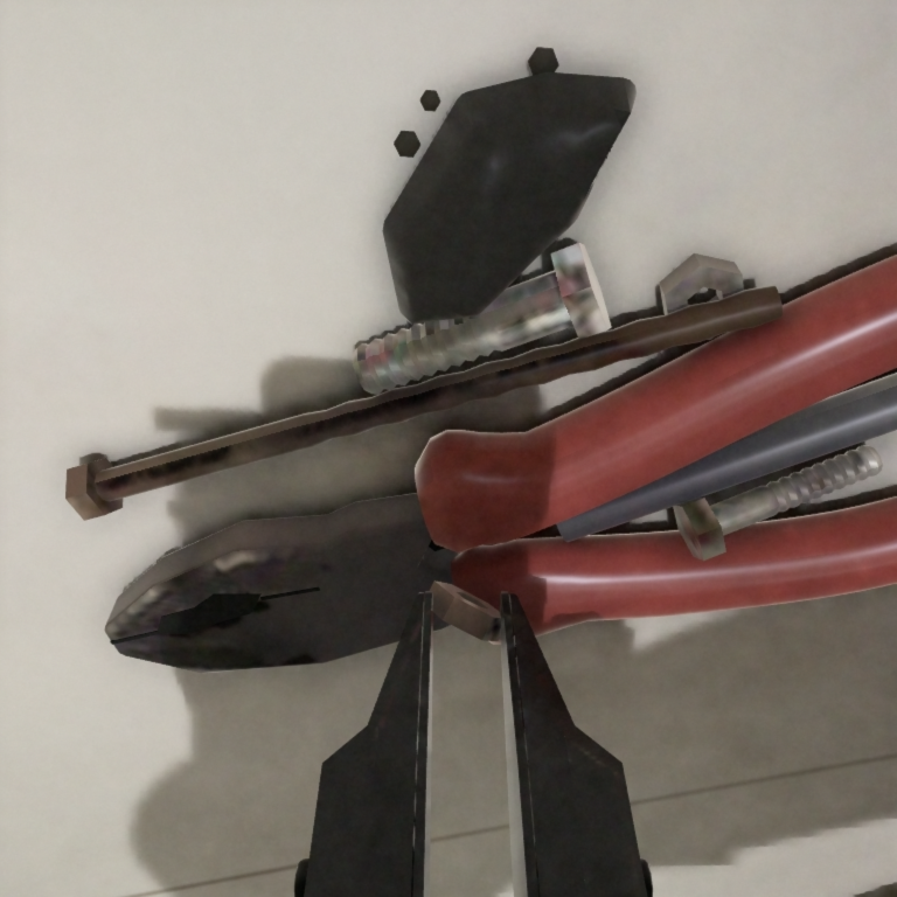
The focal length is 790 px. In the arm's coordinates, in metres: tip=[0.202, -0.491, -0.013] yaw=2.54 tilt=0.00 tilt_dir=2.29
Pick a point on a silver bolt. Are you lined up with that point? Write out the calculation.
Silver bolt: pixel (494, 326)
Where the gripper would land: (465, 551)
Gap right in the image ≈ 0.003 m
Gap up in the image ≈ 0.043 m
Image right, in the arm's axes = (cos(yaw), sin(yaw)) = (cos(2.54), sin(2.54)) = (-0.824, 0.566)
Image up, in the arm's axes = (-sin(yaw), cos(yaw)) = (-0.566, -0.824)
Move = gap right × image right + gap up × image up = 0.003 × (-0.824, 0.566) + 0.043 × (-0.566, -0.824) = (-0.027, -0.034) m
New position = tip + move = (0.202, -0.491) + (-0.027, -0.034) = (0.175, -0.525) m
Length of the move = √((-0.027)² + (-0.034)²) = 0.043 m
Lined up (within 0.02 m)? 0.043 ≥ 0.02, so no
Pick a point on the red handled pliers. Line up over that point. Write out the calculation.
Red handled pliers: pixel (485, 495)
Where the gripper would land: (465, 551)
Gap right in the image ≈ 0.002 m
Gap up in the image ≈ 0.016 m
Image right, in the arm's axes = (cos(yaw), sin(yaw)) = (cos(2.54), sin(2.54)) = (-0.824, 0.566)
Image up, in the arm's axes = (-sin(yaw), cos(yaw)) = (-0.566, -0.824)
Move = gap right × image right + gap up × image up = 0.002 × (-0.824, 0.566) + 0.016 × (-0.566, -0.824) = (-0.011, -0.012) m
New position = tip + move = (0.202, -0.491) + (-0.011, -0.012) = (0.191, -0.503) m
Length of the move = √((-0.011)² + (-0.012)²) = 0.016 m
Lined up before the move (within 0.02 m)? 0.016 < 0.02, so yes
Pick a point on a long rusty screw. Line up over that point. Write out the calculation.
Long rusty screw: pixel (197, 460)
Where the gripper would land: (465, 551)
Gap right in the image ≈ -0.043 m
Gap up in the image ≈ 0.018 m
Image right, in the arm's axes = (cos(yaw), sin(yaw)) = (cos(2.54), sin(2.54)) = (-0.824, 0.566)
Image up, in the arm's axes = (-sin(yaw), cos(yaw)) = (-0.566, -0.824)
Move = gap right × image right + gap up × image up = -0.043 × (-0.824, 0.566) + 0.018 × (-0.566, -0.824) = (0.025, -0.039) m
New position = tip + move = (0.202, -0.491) + (0.025, -0.039) = (0.227, -0.530) m
Length of the move = √(0.025² + (-0.039)²) = 0.046 m
Lined up before the move (within 0.02 m)? 0.046 ≥ 0.02, so no
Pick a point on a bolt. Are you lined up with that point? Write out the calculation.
Bolt: pixel (708, 527)
Where the gripper would land: (465, 551)
Gap right in the image ≈ 0.038 m
Gap up in the image ≈ 0.009 m
Image right, in the arm's axes = (cos(yaw), sin(yaw)) = (cos(2.54), sin(2.54)) = (-0.824, 0.566)
Image up, in the arm's axes = (-sin(yaw), cos(yaw)) = (-0.566, -0.824)
Move = gap right × image right + gap up × image up = 0.038 × (-0.824, 0.566) + 0.009 × (-0.566, -0.824) = (-0.036, 0.014) m
New position = tip + move = (0.202, -0.491) + (-0.036, 0.014) = (0.166, -0.477) m
Length of the move = √((-0.036)² + 0.014²) = 0.039 m
Lined up (within 0.02 m)? 0.039 ≥ 0.02, so no
